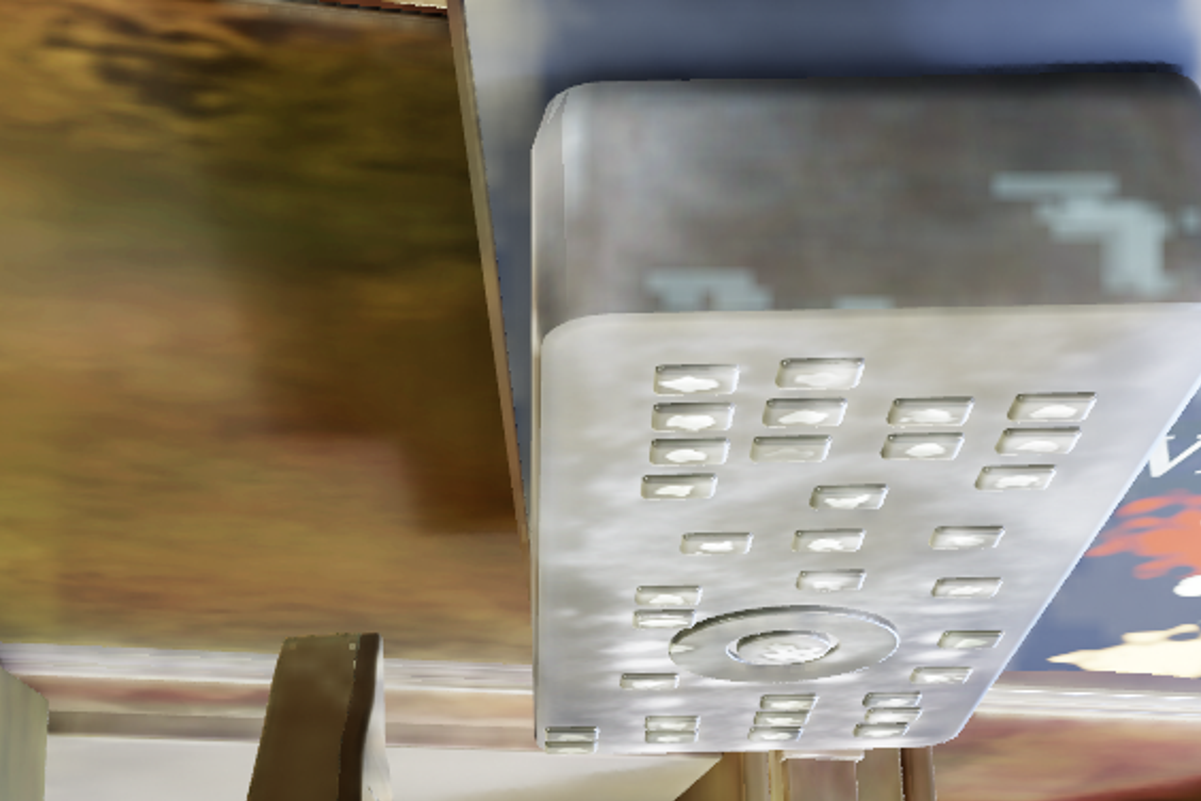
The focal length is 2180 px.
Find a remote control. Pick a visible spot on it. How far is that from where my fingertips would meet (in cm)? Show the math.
Where the fingertips would meet: pixel (886, 698), depth ≈ 17.1 cm
Remote control: pixel (727, 303), depth ≈ 17.5 cm
Ahead = object depth − fingertip depth = 17.5 − 17.1 = 0.4 cm
Right of the fingertips ≈ -1.2 cm
Down from the fingertips ≈ -3.2 cm
Distance = √(ahead² + right² + down²) = √(0.4² + (-1.2)² + (-3.2)²) = 3.4 cm
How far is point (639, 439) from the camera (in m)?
0.198
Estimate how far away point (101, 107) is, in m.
0.244
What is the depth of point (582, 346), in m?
0.179
